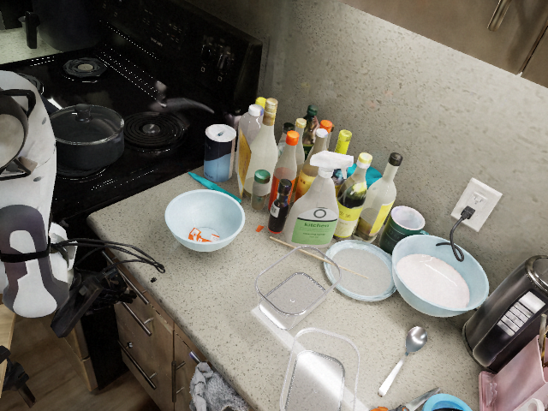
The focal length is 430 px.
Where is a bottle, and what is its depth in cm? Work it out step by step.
Location: (376, 199)
Edges: (367, 191), (392, 203)
Apparent size = √((392 − 367)² + (203 − 191)²) = 28 px
Actual size ≈ 6.7 cm
Depth = focal length × actual size ÷ apparent size = 430 × 6.7 ÷ 28 = 102.9 cm
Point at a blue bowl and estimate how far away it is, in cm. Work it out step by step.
Location: (401, 249)
Edges: (393, 275), (486, 275)
Apparent size = 486 − 393 = 93 px
Actual size ≈ 21.8 cm
Depth = focal length × actual size ÷ apparent size = 430 × 21.8 ÷ 93 = 100.8 cm
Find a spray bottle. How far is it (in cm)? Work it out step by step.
Location: (321, 202)
Edges: (292, 206), (338, 219)
Apparent size = √((338 − 292)² + (219 − 206)²) = 48 px
Actual size ≈ 11.5 cm
Depth = focal length × actual size ÷ apparent size = 430 × 11.5 ÷ 48 = 103.0 cm
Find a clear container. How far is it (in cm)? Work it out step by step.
Location: (310, 267)
Edges: (262, 313), (327, 256)
Apparent size = √((327 − 262)² + (313 − 256)²) = 86 px
Actual size ≈ 19.5 cm
Depth = focal length × actual size ÷ apparent size = 430 × 19.5 ÷ 86 = 97.5 cm
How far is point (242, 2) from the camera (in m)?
1.238
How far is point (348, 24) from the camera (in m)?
1.027
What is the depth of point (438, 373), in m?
0.876
